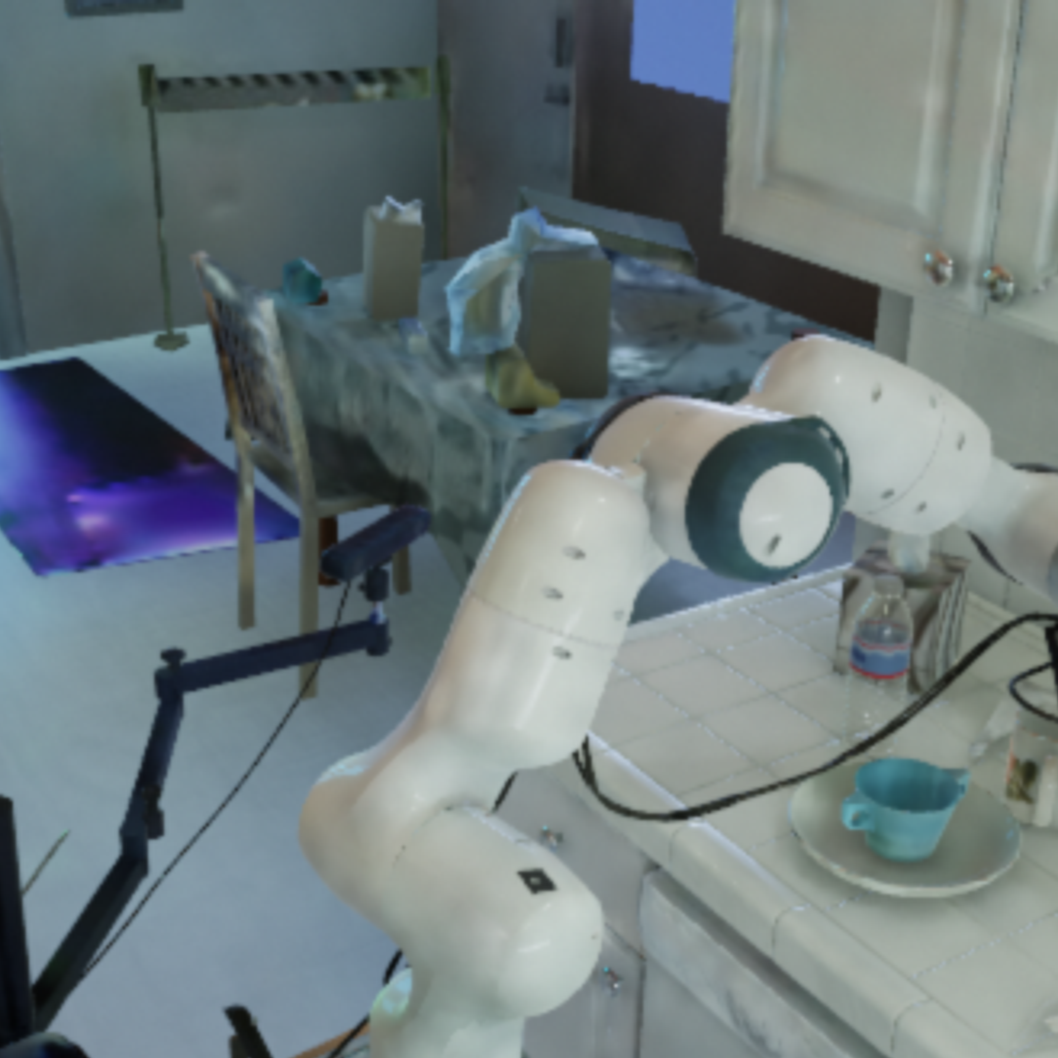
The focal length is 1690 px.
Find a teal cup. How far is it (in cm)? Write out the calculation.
Location: (889, 821)
Endpoints: (855, 782), (945, 823)
Size in the image = √((945 - 855)² + (823 - 782)²) = 99 px
True size ≈ 9.4 cm
Depth = focal length × true size / size in the image = 1690 × 9.4 / 99 = 160.5 cm
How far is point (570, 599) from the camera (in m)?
1.083
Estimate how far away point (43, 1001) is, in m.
1.376
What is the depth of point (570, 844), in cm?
188.2
